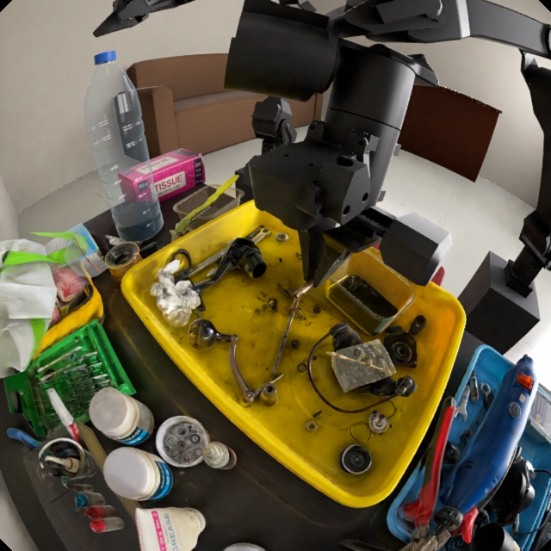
Operator: What is the distance between the camera and the red handled pliers seen at (428, 491)?
Robot: about 13.7cm
Operator: Need the closer of the point at (116, 474) and the point at (163, 94) to the camera.
Robot: the point at (116, 474)
Operator: Tell me how far it is between the point at (164, 243) and the red handled pliers seen at (428, 491).
Robot: about 46.8cm
Operator: Depth of the point at (519, 266) from the viewer?
Robot: about 34.7cm
